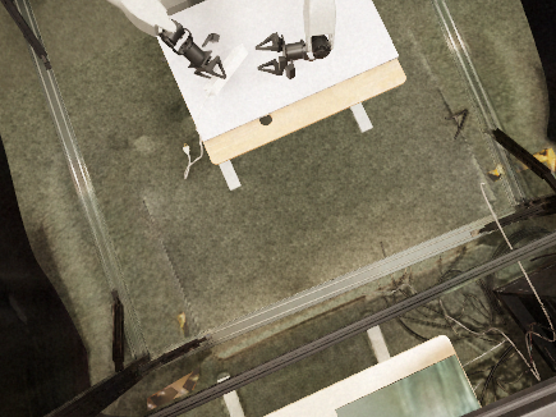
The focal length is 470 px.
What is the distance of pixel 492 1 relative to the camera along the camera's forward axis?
249.6cm

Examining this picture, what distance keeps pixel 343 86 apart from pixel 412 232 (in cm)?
90.5

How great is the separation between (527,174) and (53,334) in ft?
7.864

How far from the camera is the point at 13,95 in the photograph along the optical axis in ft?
7.968

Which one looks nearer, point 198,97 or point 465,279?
point 465,279

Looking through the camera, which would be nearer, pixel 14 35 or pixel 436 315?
pixel 436 315

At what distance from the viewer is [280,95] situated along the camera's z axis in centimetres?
175.8

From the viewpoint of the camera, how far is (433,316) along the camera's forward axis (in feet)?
7.480

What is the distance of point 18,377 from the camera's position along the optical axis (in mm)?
1752

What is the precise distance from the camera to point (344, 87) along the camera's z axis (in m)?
1.781

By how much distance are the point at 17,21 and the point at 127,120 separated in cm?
67.6

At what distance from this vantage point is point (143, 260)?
7.598ft

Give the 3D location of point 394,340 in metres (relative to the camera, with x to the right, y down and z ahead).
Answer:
(0.567, 0.645, 2.265)

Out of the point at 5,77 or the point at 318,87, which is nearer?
the point at 318,87

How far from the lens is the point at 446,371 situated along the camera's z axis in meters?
1.531

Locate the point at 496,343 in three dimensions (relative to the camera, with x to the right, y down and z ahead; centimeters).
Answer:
(106.3, 65.6, 226.3)

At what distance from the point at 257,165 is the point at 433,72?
1033 millimetres
